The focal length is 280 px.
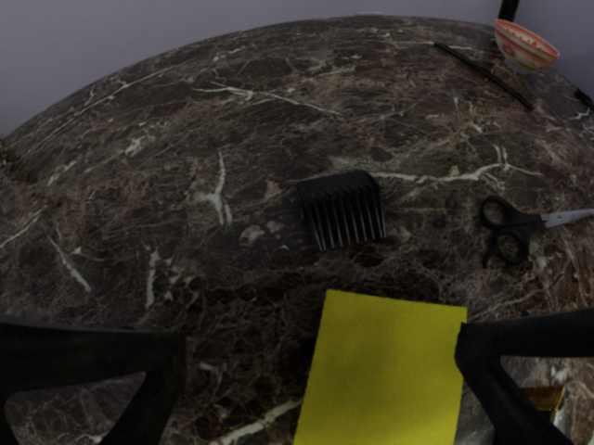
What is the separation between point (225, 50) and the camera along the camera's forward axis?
32.4cm

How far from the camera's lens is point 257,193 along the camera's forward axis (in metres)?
0.187

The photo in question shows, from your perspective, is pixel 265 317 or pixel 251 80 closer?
pixel 265 317

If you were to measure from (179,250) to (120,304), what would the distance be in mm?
54

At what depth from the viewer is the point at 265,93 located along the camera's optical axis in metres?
0.253

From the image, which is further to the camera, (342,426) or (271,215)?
(271,215)

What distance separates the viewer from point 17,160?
259 mm

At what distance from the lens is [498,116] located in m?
0.226

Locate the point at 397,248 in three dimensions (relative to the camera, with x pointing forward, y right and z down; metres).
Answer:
(0.159, 0.060, 0.016)

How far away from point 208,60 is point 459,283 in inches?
14.38

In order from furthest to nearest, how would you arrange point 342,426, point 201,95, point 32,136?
point 32,136 > point 201,95 > point 342,426

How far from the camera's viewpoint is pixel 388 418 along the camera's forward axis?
0.090 m

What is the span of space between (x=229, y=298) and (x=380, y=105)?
20.7cm

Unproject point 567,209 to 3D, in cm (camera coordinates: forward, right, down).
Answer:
(16.3, 23.6, -1.2)

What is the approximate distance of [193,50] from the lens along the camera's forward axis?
339mm

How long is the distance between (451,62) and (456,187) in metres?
0.231

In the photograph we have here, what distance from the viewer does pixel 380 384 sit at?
98 mm
